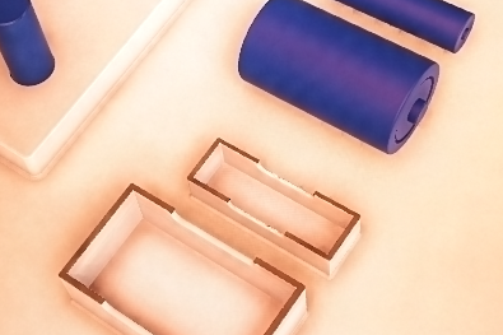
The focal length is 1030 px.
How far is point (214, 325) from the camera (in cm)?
32.5
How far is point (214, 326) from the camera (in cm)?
32.5
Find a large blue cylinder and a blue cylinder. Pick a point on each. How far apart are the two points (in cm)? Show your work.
Large blue cylinder: at (347, 97), depth ≈ 32.6 cm
Blue cylinder: at (0, 7), depth ≈ 34.0 cm
Difference across the image ≈ 11.5 cm
Depth difference = 34.0 - 32.6 = 1.4 cm
Straight-line distance = √(difference across the image² + depth difference²) = √(11.5² + 1.4²) = 11.6 cm
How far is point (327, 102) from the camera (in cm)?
33.1
